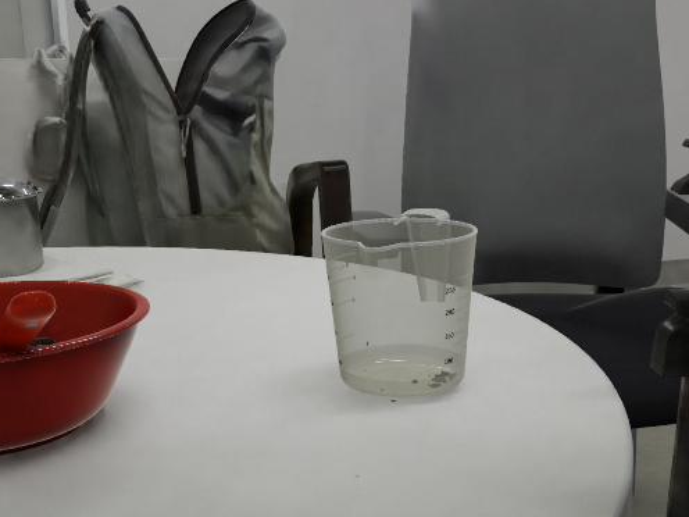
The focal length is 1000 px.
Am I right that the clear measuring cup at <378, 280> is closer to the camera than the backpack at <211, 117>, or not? Yes.
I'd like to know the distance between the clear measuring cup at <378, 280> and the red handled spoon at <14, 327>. 7.0 inches.
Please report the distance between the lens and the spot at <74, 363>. 17.7 inches.
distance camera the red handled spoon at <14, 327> 15.7 inches.
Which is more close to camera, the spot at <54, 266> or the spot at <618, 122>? The spot at <54, 266>.
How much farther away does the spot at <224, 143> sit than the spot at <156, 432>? 31.7 inches.
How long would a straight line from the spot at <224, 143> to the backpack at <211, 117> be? 1.5 inches.
